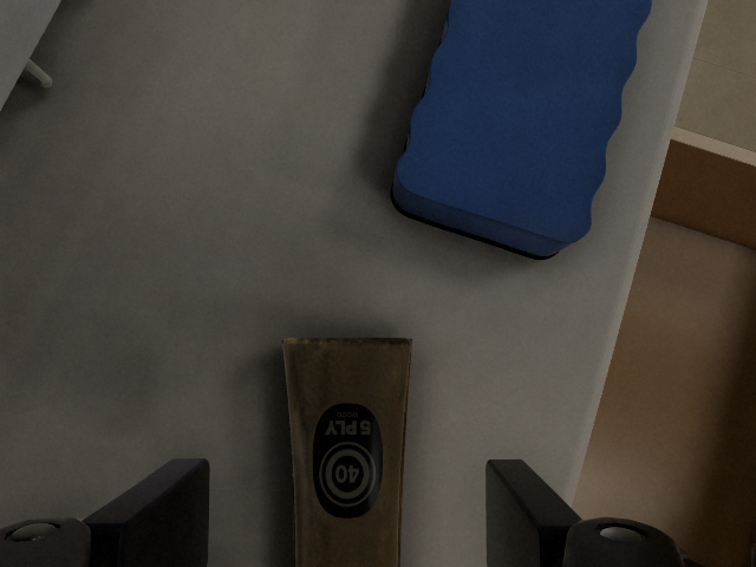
| side offset from the jaws to point (204, 391) | Left: 42 millimetres |
| TCP approach distance the blue sponge | 27 millimetres |
| the red ping pong paddle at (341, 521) forward separation from the fingertips along the tool axis | 17 millimetres |
| vertical aim offset for point (47, 259), gripper frame | Up: 55 millimetres |
| fingertip-to-blue sponge lateral offset | Right: 36 millimetres |
